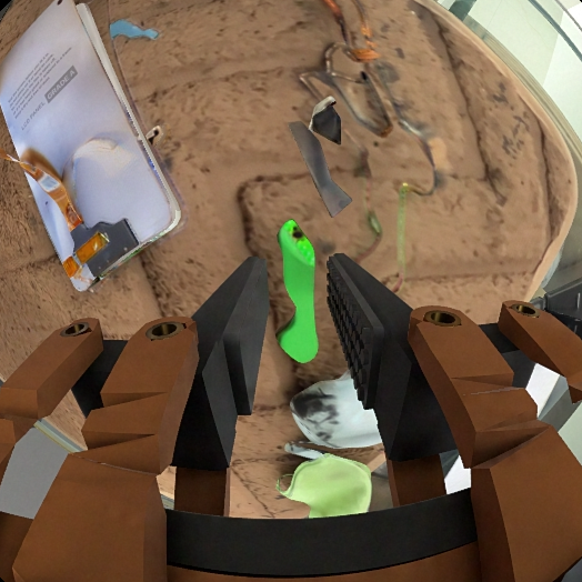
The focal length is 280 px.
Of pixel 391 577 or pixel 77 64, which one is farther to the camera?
pixel 77 64

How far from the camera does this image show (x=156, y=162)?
10.7cm

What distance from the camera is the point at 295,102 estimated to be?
0.101 metres

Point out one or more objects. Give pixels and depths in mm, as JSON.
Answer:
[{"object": "light green cloth", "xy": [350, 489], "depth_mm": 156}, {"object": "white phone display", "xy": [56, 130], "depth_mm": 93}, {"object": "small dark grey scrap", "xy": [331, 119], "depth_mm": 101}, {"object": "small grey blade", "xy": [339, 202], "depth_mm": 113}, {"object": "bright green plastic strip", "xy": [292, 246], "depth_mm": 117}]

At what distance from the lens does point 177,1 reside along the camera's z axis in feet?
0.259

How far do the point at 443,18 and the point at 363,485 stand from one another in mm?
283

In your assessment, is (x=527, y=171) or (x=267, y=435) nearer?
(x=527, y=171)

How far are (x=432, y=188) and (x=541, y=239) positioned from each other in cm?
8.4

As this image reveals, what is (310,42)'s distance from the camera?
0.091 meters

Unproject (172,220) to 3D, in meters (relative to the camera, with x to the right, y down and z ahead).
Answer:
(-0.051, -0.031, 0.113)

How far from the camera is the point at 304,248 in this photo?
0.384 ft

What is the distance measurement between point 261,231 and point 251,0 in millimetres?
118

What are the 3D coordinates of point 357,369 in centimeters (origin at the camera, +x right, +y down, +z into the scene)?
(1.4, 1.7, 5.8)

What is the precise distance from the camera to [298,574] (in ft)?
0.040

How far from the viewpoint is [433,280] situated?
0.125m

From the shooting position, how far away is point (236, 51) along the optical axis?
0.301ft

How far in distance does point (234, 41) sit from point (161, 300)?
0.421 ft

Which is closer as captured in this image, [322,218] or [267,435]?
[322,218]
